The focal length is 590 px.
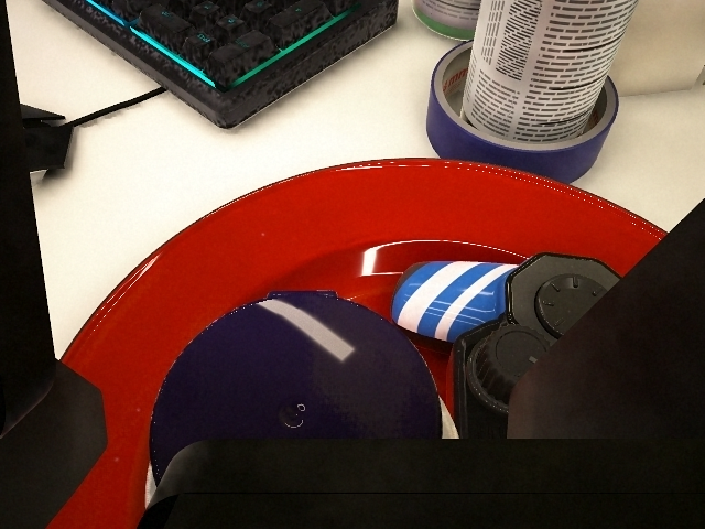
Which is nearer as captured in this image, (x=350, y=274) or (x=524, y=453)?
(x=524, y=453)

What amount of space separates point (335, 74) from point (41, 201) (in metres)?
0.162

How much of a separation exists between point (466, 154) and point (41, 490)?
0.222m

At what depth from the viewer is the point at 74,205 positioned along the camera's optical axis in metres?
0.269

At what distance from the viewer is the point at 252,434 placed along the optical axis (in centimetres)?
9.1

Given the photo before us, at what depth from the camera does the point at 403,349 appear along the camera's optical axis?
0.327 feet

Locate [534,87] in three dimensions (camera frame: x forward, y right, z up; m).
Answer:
(0.241, 0.074, 0.072)

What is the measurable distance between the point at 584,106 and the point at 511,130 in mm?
31

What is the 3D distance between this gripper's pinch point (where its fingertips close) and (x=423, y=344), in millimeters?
112

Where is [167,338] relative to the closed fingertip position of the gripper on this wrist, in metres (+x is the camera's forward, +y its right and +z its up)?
(0.103, -0.058, 0.001)

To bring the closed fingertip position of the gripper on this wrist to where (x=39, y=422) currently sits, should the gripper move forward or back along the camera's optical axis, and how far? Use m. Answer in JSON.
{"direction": "back", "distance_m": 0.022}

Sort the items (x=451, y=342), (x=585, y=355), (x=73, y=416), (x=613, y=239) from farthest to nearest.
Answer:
(x=613, y=239) > (x=451, y=342) > (x=73, y=416) > (x=585, y=355)

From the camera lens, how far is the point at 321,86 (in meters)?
0.318

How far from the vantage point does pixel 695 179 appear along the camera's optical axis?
0.278 metres

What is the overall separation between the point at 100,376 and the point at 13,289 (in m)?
0.200

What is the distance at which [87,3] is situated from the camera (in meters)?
0.332

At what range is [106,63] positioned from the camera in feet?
1.084

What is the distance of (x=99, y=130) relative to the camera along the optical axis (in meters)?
0.298

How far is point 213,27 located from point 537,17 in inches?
6.73

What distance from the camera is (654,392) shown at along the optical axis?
0.195 feet

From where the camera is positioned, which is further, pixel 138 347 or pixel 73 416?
pixel 138 347

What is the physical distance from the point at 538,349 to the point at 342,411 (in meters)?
0.093

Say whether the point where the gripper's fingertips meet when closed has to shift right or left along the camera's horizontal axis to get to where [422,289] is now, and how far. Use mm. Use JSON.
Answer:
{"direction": "right", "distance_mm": 33}

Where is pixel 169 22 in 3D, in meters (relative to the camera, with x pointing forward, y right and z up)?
(0.302, -0.094, 0.124)

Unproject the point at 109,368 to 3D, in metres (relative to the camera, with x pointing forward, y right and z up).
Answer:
(0.201, -0.083, -0.035)

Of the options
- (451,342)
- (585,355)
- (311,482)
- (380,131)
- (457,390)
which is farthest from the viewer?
(380,131)

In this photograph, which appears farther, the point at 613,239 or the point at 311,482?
the point at 613,239
